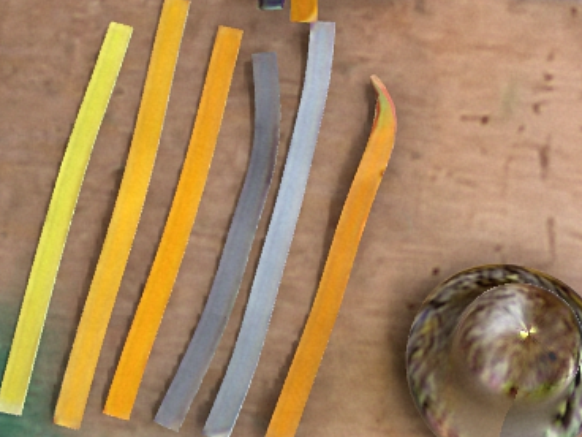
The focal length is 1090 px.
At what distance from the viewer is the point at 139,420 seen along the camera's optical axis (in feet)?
1.142

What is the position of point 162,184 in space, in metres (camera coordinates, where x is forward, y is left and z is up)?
(0.371, 0.044, 0.011)

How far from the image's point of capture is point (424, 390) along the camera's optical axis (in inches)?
13.23

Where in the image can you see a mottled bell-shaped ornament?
[530, 358]

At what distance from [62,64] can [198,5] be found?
0.171 ft

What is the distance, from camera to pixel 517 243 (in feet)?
1.193

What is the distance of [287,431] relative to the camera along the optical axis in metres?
0.339

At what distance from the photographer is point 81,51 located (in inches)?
15.15

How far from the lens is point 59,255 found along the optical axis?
14.23 inches

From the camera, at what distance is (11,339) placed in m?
0.356

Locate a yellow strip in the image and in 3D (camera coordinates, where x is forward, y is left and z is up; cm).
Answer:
(21,368), at (35.1, 8.7, -4.8)

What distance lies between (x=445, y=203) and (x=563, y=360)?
0.078 metres

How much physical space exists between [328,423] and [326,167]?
86 millimetres

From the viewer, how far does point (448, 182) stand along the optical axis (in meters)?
0.370

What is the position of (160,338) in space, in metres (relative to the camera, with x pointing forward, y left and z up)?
(0.356, 0.043, -0.039)

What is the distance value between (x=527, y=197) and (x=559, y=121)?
1.17 inches
